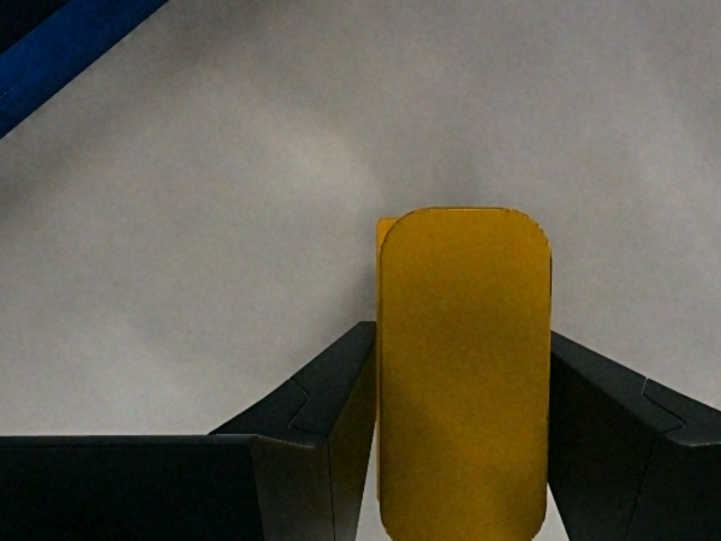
How far back from the lens is the yellow block near 434,406 (mm)? Answer: 79
Measure how much further back pixel 100,326 is relative to pixel 431,392. I need it in mm. Answer: 82
Pixel 53,130 is it farther from camera than pixel 543,415? (yes/no) Answer: Yes.
How far away from the viewer does pixel 305,375 sit (mm)? Answer: 76
What's the z-distance of pixel 623,88 from the camera (mm)? Answer: 153
